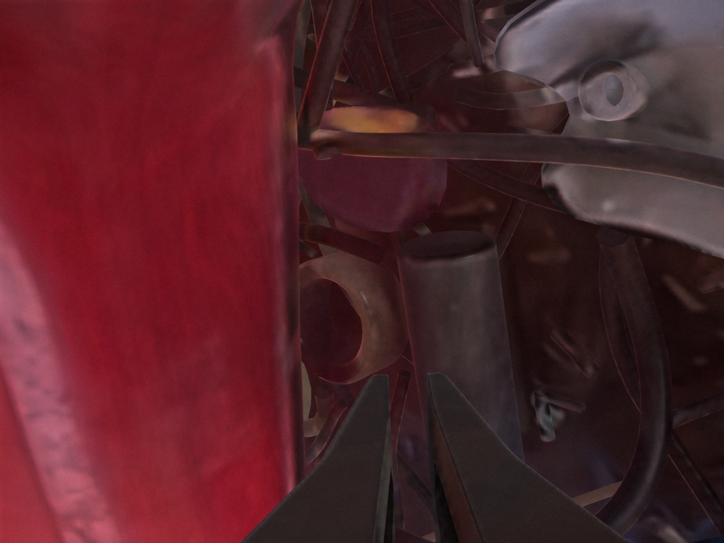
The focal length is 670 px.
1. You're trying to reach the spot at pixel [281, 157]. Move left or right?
Left
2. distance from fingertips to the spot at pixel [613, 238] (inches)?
About 1.8 in
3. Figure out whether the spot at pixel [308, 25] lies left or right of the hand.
Left
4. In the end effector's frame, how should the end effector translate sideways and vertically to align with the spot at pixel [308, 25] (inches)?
0.9 in to the left; 1.8 in up
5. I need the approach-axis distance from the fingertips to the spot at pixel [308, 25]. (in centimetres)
About 9.1 cm
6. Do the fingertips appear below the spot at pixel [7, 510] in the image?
No
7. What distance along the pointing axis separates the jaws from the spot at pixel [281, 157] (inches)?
About 0.5 in
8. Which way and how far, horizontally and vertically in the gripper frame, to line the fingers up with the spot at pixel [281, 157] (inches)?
0.8 in to the left; 1.6 in up
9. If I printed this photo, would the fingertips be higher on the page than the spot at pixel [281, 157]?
No
